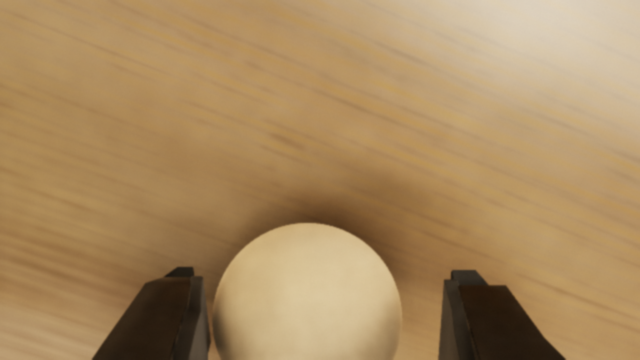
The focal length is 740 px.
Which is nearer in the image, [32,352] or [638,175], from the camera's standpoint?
[638,175]

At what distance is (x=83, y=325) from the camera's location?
0.187 m

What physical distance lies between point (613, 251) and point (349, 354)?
0.076 metres

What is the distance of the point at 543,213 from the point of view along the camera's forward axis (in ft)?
0.568

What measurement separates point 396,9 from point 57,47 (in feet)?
0.235

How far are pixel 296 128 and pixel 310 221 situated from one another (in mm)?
24

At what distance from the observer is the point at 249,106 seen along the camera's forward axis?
0.529 ft

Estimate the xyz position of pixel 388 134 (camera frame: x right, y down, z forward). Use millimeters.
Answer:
(15, -10, 164)

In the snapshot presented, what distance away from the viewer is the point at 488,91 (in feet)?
0.524

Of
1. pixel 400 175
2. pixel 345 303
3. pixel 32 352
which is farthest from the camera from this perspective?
pixel 32 352

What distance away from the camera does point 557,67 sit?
0.157 metres

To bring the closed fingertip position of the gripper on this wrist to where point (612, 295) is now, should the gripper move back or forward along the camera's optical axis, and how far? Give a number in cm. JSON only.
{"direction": "forward", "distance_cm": 2.4}

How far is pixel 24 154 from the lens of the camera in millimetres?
166

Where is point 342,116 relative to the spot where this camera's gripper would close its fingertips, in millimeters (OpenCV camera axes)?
(4, -42, 2)

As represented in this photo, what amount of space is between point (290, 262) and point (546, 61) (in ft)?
0.227

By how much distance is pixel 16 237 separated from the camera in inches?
6.92

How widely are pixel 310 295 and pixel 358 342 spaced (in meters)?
0.013

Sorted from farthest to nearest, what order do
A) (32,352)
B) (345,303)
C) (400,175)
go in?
(32,352), (400,175), (345,303)

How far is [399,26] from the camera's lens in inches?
6.04

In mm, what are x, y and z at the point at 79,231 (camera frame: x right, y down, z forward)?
(-57, 12, 175)

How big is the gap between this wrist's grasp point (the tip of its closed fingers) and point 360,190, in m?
0.029

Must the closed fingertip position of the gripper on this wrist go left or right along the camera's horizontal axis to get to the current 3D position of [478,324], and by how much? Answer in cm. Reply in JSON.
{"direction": "right", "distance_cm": 2.9}

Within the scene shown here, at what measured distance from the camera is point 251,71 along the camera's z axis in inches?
6.20

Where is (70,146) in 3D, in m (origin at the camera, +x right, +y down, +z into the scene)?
(-0.056, -0.008, 0.165)

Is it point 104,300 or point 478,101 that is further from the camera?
point 104,300
